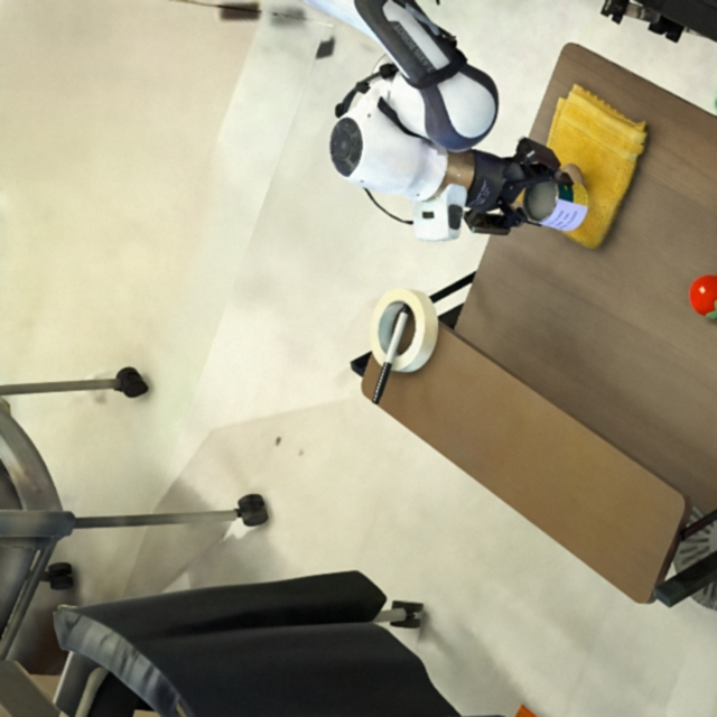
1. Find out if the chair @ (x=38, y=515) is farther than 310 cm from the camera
yes
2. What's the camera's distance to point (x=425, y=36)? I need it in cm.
It's 309 cm away.
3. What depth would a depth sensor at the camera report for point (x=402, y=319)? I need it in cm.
I'd estimate 359 cm.
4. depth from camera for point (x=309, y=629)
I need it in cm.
Looks like 439 cm.
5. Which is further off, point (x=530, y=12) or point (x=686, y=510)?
Point (x=530, y=12), by depth.
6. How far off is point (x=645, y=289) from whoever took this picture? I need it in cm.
345 cm from the camera.
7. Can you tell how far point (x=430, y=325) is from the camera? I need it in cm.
I'd say 355 cm.
